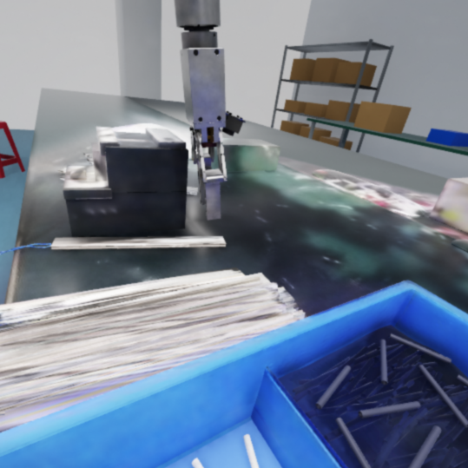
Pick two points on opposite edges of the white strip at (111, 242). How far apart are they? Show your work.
True size ≈ 30.8 cm
Edges: (18, 246), (223, 239)
Size in the image = √((223 - 18)² + (246 - 239)²) = 205 px
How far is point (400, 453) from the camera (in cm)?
18.4
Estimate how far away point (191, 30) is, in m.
0.33
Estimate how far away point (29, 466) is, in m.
0.13
